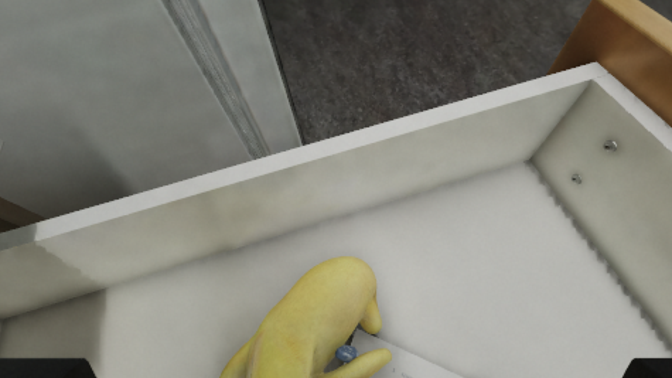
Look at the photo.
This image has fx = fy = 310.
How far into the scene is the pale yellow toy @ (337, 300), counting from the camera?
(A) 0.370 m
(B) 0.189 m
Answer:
B
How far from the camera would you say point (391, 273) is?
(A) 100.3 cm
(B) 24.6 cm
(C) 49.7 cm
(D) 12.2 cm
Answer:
B
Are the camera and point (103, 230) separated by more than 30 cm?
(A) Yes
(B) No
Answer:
B
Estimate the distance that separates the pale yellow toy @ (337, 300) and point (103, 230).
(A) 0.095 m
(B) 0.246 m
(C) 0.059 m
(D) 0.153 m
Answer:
D
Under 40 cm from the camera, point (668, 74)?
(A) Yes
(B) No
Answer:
A
